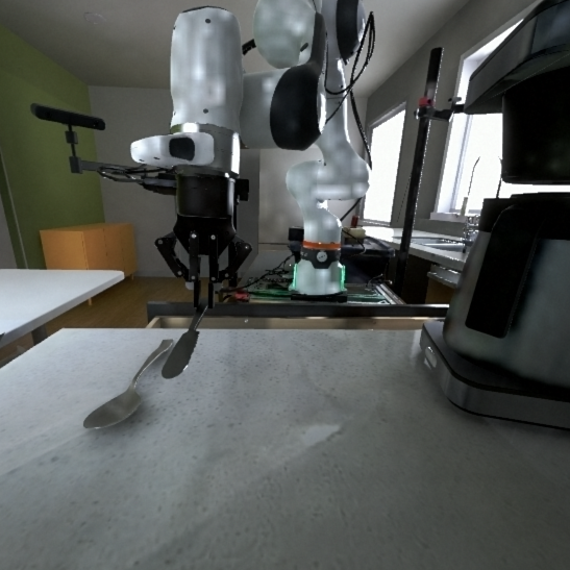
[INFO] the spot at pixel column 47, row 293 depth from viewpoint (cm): 119.0
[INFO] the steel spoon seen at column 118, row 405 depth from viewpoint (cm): 28.3
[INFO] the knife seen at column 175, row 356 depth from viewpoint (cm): 28.4
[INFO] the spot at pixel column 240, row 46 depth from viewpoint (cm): 36.3
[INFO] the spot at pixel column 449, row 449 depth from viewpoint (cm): 26.0
